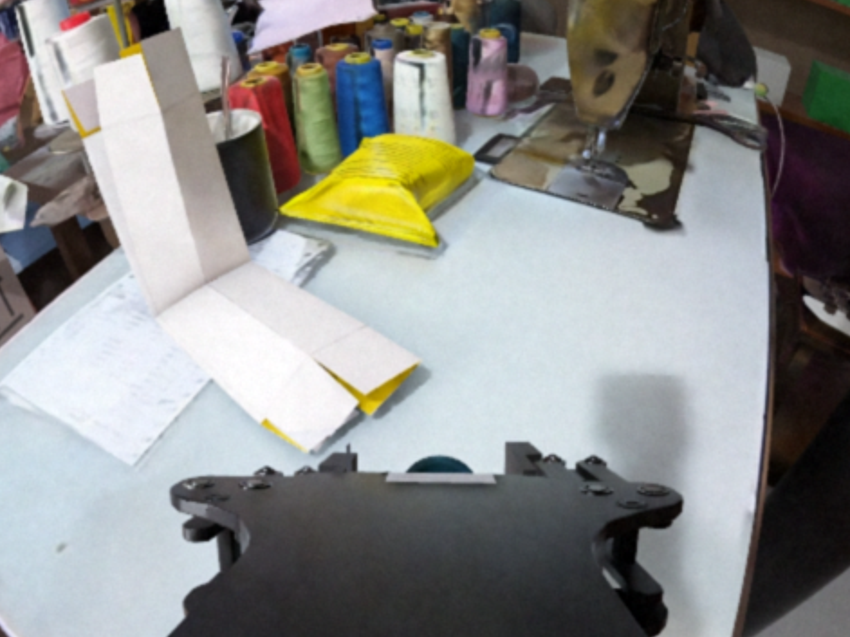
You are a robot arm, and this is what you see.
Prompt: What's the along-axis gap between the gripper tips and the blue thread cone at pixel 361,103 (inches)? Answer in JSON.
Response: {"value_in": 13.0}

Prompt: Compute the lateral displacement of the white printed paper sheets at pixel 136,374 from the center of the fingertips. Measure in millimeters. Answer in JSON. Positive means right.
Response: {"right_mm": -197}

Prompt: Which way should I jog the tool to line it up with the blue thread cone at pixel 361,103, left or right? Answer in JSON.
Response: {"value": "left"}

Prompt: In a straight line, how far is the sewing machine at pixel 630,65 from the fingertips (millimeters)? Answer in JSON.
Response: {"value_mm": 410}

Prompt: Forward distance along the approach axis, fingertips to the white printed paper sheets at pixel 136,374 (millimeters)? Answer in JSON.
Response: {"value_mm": 166}

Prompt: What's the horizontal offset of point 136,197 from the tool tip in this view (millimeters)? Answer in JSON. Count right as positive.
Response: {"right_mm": -195}

